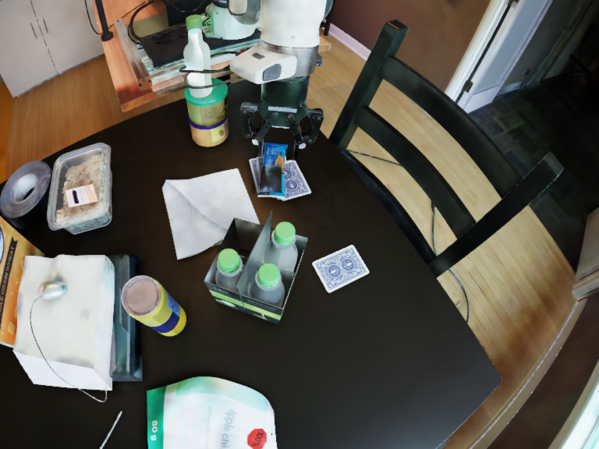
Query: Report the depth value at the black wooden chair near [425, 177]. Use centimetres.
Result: 57.1 centimeters
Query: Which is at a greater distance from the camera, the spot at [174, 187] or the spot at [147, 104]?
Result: the spot at [147, 104]
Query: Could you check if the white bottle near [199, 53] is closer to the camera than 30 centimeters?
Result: no
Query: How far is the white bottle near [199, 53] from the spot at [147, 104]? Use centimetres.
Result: 156.6 centimeters
